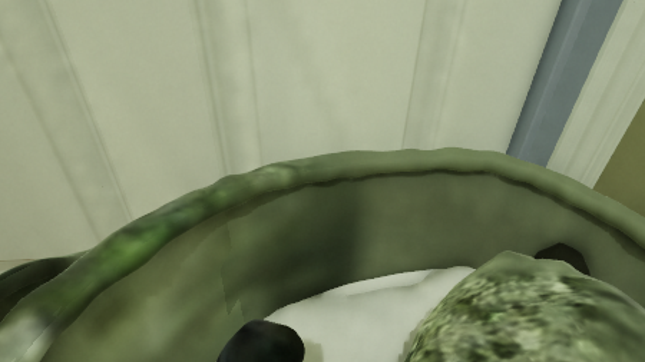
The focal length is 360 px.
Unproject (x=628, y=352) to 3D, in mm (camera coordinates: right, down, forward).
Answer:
(181, 101, 165)

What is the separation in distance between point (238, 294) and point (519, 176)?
28.8 centimetres

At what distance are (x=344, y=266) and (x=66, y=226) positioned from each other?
31.1 cm

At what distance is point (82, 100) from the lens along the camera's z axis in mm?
413

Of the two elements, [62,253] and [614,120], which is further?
[62,253]

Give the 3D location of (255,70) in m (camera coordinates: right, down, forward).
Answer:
(-0.053, -0.100, 0.389)

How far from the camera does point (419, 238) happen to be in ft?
1.32

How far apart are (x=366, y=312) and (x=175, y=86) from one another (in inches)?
11.40

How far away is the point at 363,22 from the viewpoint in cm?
36.2

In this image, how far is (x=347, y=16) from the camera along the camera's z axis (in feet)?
1.18

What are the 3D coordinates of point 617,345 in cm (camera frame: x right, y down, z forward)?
(17.6, 9.8, 16.9)

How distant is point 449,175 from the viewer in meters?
0.36

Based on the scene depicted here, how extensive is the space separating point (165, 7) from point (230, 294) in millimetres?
245

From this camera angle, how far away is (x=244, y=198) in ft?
0.94

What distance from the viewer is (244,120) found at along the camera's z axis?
423mm

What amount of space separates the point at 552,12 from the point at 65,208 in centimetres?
55.5

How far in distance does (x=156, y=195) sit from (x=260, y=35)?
0.705 ft

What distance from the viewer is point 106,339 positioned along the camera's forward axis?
23.8 cm

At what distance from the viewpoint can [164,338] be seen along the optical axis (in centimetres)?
28.5
